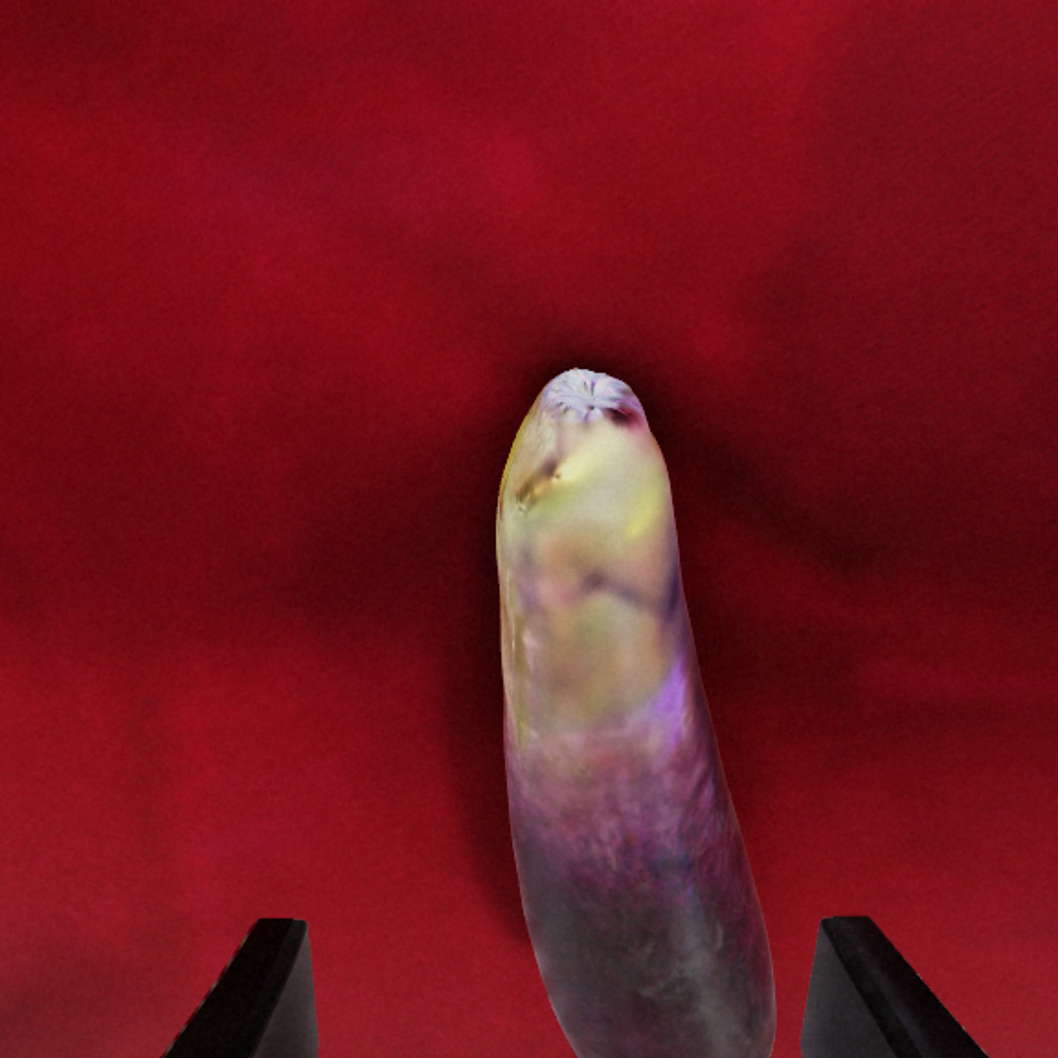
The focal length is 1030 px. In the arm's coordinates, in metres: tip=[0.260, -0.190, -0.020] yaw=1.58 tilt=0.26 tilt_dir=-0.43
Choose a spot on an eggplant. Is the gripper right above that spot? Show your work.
Eggplant: pixel (590, 787)
Going straight down, the gripper lands at: (582, 743)
Offset right in the picture ≈ 0.001 m
Offset up in the picture ≈ -0.007 m
Picture right, in the arm's axes = (cos(yaw), sin(yaw)) = (cos(1.58), sin(1.58)) = (-0.009, 1.000)
Picture up, in the arm's axes = (-sin(yaw), cos(yaw)) = (-1.000, -0.009)
Move = offset right * picture right + offset up * picture up = 0.001 * (-0.009, 1.000) + (-0.007) * (-1.000, -0.009) = (0.007, 0.001) m
Target = tip + move = (0.260, -0.190) + (0.007, 0.001) = (0.267, -0.189) m
Distance to move = sqrt(0.007^2 + 0.001^2) = 0.007 m
Lined up (within 0.02 m)? 0.007 < 0.02, so yes
